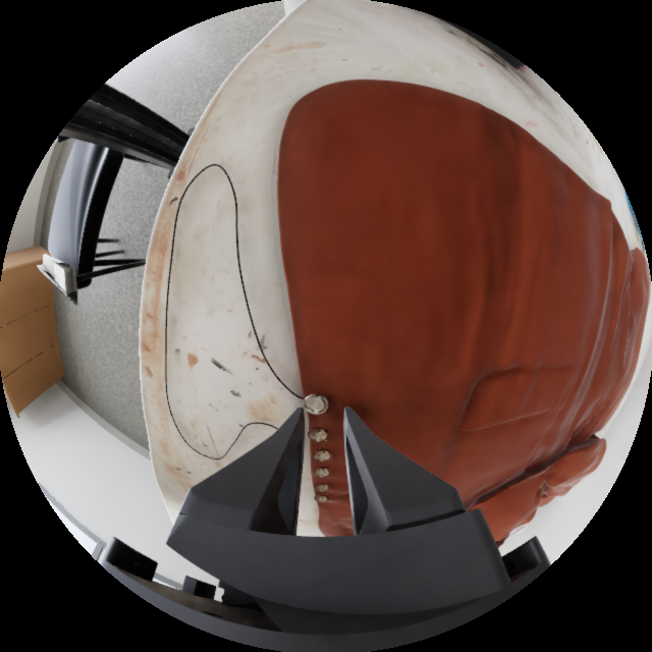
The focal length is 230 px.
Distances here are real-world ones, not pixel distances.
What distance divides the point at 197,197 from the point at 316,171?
0.207ft

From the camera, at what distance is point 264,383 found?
0.128 metres

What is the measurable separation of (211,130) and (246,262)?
80 millimetres

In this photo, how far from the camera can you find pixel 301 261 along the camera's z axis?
0.097m

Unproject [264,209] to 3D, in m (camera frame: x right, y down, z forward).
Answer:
(-0.029, -0.056, 0.096)

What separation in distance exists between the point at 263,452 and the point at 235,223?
0.322ft

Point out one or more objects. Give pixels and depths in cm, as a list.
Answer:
- chair [85, 249]: 39.5 cm

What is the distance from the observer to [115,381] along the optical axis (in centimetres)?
110.5

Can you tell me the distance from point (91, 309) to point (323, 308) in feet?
5.778

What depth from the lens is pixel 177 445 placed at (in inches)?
6.03

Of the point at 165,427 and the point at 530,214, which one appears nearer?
the point at 530,214

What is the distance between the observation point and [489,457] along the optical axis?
156 mm

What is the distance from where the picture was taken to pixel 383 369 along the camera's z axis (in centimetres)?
11.5

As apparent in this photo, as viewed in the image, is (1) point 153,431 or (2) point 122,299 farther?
(2) point 122,299

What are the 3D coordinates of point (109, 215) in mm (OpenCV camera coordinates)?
(-1214, -620, 741)

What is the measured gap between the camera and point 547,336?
0.111 metres

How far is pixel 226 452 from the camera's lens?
0.149 m

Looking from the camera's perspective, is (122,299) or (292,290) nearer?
(292,290)
